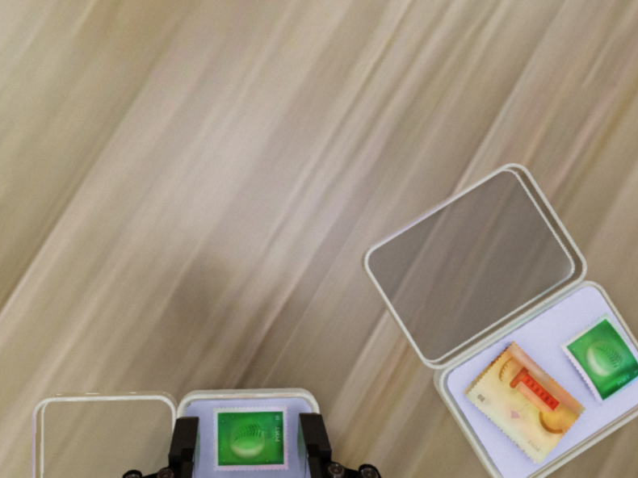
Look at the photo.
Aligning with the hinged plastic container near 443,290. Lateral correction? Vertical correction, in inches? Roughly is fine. 3 inches to the right, 1 inch up
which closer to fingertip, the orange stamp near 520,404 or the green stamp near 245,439 the green stamp
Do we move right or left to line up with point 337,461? right
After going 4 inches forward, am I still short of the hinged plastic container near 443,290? no
